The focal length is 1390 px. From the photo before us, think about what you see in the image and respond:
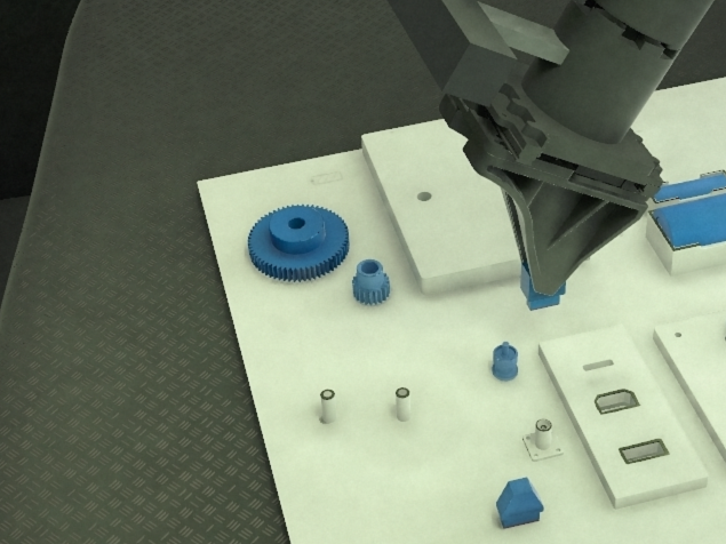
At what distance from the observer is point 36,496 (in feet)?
2.416

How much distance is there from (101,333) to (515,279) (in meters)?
0.248

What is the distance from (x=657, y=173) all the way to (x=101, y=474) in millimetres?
331

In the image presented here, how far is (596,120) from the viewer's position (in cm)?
64.8

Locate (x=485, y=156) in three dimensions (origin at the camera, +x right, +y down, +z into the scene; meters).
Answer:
(0.057, -0.054, 0.643)

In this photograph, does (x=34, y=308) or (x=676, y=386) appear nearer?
(x=676, y=386)

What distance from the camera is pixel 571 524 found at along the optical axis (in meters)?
0.691

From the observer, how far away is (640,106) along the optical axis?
65.6 centimetres

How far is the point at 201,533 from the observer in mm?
711

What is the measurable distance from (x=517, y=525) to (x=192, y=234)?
31.0 cm

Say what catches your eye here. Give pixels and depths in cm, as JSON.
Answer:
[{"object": "small blue block", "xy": [516, 497], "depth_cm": 67.5}, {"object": "large blue cylinder", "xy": [707, 218], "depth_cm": 81.2}]

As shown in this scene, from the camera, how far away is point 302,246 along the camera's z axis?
838mm

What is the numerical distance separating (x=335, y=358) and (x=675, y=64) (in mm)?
377

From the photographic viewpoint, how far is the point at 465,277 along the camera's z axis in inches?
32.30

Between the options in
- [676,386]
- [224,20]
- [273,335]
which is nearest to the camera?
[676,386]

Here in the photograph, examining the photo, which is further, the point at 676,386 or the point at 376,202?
the point at 376,202

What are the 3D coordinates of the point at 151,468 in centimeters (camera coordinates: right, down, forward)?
(-11.3, 10.5, 74.6)

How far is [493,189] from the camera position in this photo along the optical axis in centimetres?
87.2
